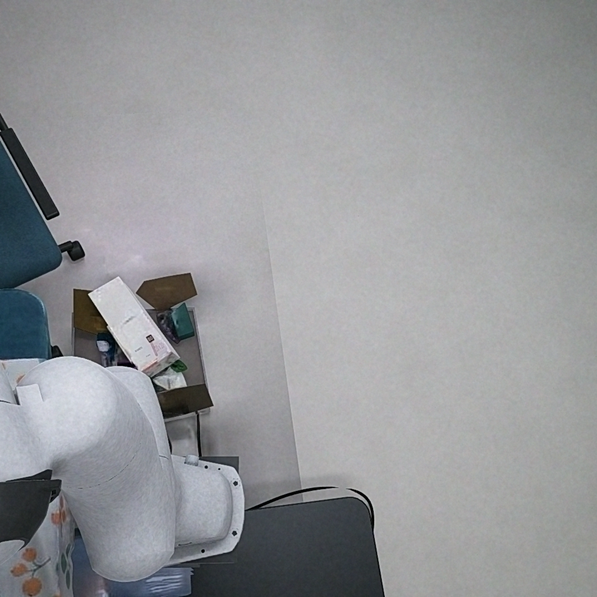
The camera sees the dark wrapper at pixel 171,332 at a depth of 1.8 m.
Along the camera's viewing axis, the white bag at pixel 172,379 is 1.7 m out.
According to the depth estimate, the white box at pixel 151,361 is 1.7 m from the camera.
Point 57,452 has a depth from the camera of 0.6 m.
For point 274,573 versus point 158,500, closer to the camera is point 158,500.
